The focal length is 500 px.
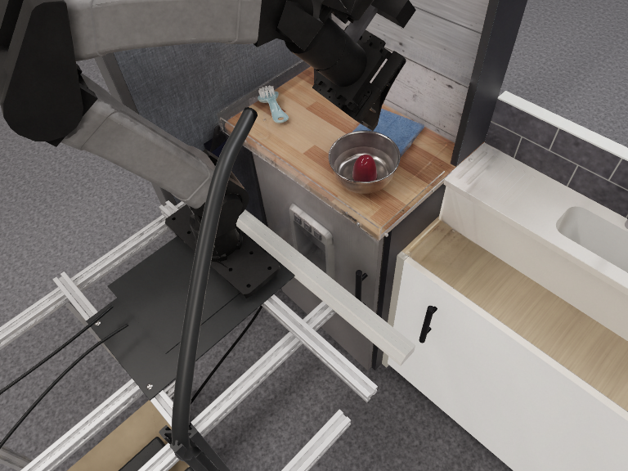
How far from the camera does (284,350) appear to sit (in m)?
0.69

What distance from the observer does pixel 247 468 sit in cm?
113.6

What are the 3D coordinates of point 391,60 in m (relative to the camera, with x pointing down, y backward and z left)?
(-0.228, -0.652, -0.101)

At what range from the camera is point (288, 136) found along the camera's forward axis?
911 millimetres

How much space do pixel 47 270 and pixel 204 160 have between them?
1.12 metres

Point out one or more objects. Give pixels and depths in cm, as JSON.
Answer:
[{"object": "light blue brush", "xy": [271, 97], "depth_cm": 94.8}, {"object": "metal bowl", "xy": [361, 141], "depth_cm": 85.3}]

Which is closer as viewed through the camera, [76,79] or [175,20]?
[76,79]

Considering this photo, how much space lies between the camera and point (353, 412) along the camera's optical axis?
47.19 inches

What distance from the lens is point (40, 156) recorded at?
180.1 cm

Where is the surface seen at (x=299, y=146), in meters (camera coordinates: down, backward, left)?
(-0.158, -0.892, 0.026)

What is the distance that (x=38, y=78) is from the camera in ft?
1.35

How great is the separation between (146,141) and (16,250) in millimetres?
1266

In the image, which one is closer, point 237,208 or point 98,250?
point 237,208

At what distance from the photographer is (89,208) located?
1.64 meters

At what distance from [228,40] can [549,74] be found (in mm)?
1788

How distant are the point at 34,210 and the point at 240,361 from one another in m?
0.91

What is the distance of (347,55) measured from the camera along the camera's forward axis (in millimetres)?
606

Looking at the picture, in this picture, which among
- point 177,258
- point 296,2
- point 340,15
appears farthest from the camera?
point 177,258
